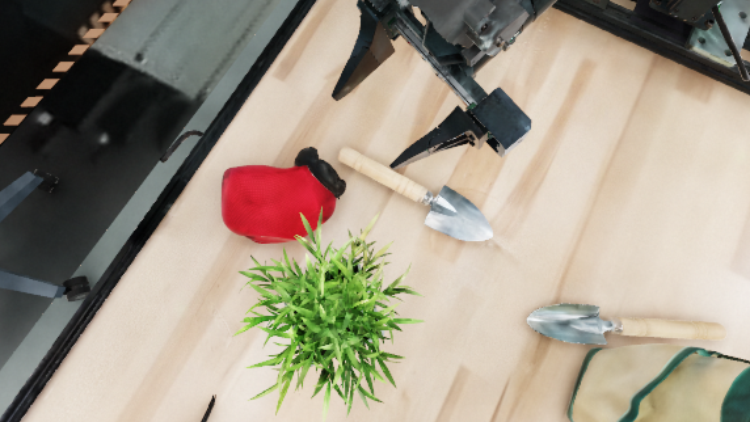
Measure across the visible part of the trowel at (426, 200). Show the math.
Physical size ≈ 17.2 cm
Opposite edges: (338, 156), (492, 233)
Apparent size = sqrt((492 - 338)^2 + (233 - 156)^2) = 172 px
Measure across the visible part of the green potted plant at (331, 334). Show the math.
Physical size ≈ 12.6 cm
Opposite edges: (302, 215), (350, 409)
Apparent size = sqrt((350 - 302)^2 + (409 - 215)^2) = 200 px
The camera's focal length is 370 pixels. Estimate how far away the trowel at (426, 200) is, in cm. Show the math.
Distance = focal length * physical size / apparent size = 370 * 17.2 / 172 = 37.0 cm
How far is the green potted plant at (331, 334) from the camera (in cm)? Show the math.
Distance = focal length * physical size / apparent size = 370 * 12.6 / 200 = 23.3 cm
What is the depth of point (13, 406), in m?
0.324
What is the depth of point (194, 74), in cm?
138.5
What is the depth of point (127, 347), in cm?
33.6
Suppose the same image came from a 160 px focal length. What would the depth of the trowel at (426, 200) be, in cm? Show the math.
Distance = focal length * physical size / apparent size = 160 * 17.2 / 172 = 16.0 cm
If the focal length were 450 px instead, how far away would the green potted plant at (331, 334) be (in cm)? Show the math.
Distance = focal length * physical size / apparent size = 450 * 12.6 / 200 = 28.4 cm
